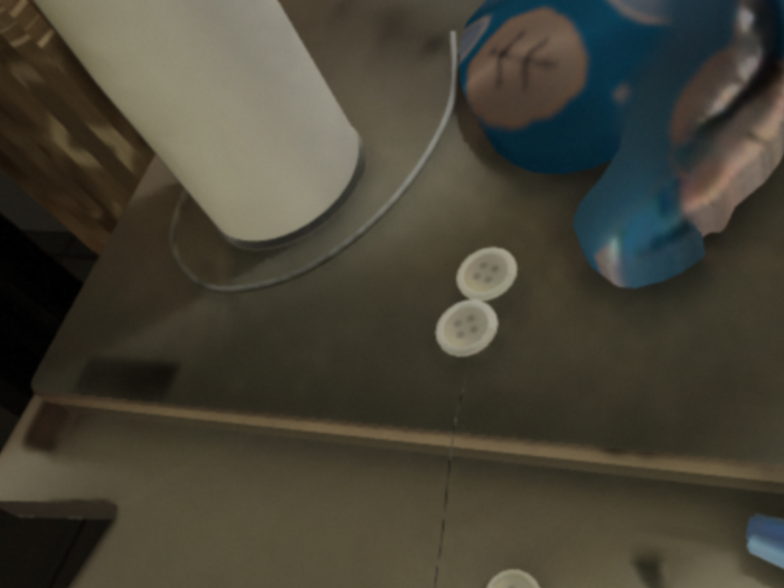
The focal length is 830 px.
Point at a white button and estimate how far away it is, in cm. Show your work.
Location: (474, 335)
Edge pixels: (444, 350), (488, 305)
Size in pixels = √((488 − 444)² + (350 − 305)²) = 63 px
Physical size ≈ 1.5 cm
Depth = focal length × physical size ÷ size in pixels = 830 × 1.5 ÷ 63 = 19.8 cm
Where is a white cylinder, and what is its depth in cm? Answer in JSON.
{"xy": [258, 140], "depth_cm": 21.8}
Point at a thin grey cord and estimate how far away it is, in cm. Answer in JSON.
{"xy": [328, 256], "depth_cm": 23.5}
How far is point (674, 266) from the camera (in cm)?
18.6
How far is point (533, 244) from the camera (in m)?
0.210
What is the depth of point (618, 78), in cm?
20.9
